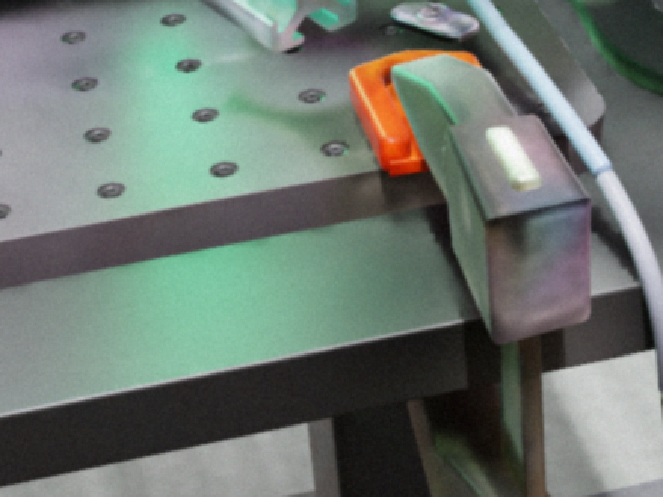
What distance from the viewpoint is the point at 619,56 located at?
50.5 cm

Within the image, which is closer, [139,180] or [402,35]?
[139,180]

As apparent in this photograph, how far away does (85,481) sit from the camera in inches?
67.86

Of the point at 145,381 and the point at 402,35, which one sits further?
the point at 402,35

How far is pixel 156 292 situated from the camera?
0.449 m

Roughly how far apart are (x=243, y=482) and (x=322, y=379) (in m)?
1.285

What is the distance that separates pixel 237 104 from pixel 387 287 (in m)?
0.071

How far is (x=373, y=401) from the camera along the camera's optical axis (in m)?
0.438

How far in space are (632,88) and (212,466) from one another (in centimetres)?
125.3

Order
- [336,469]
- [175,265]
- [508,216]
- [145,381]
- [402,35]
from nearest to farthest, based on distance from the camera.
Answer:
1. [508,216]
2. [145,381]
3. [175,265]
4. [402,35]
5. [336,469]

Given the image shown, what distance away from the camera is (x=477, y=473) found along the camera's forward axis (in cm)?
44.6

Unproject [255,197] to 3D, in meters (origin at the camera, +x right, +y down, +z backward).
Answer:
(-0.017, -0.011, -0.457)

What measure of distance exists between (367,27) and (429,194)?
0.219 ft

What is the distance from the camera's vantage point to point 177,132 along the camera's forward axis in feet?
1.578

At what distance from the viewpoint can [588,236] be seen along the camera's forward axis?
1.285ft

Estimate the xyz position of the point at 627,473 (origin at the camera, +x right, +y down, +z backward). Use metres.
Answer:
(0.238, 0.181, -1.671)

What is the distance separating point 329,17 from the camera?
518mm
